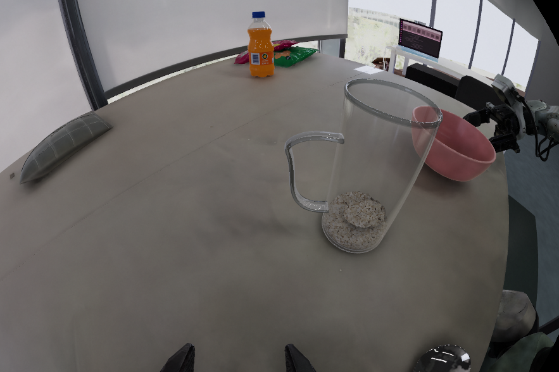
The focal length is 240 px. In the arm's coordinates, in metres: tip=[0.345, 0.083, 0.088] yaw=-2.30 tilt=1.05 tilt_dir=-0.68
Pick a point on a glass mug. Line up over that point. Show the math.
Glass mug: at (354, 221)
Where the gripper would land: (252, 358)
Error right in the image ≈ 0.077 m
Error up in the image ≈ 0.082 m
Image right, in the arm's axes = (cos(yaw), sin(yaw)) = (cos(-2.30), sin(-2.30)) = (-0.666, -0.746)
Image up, in the arm's axes = (-sin(yaw), cos(yaw)) = (0.746, -0.666)
Move = error right * image right + error up * image up = 0.077 * (-0.666, -0.746) + 0.082 * (0.746, -0.666) = (0.010, -0.112) m
Goal = tip + move = (0.345, 0.083) + (0.010, -0.112) = (0.355, -0.029) m
Distance to move = sqrt(0.010^2 + (-0.112)^2) = 0.112 m
Lined up already (within 0.02 m)? 0.112 >= 0.02, so no
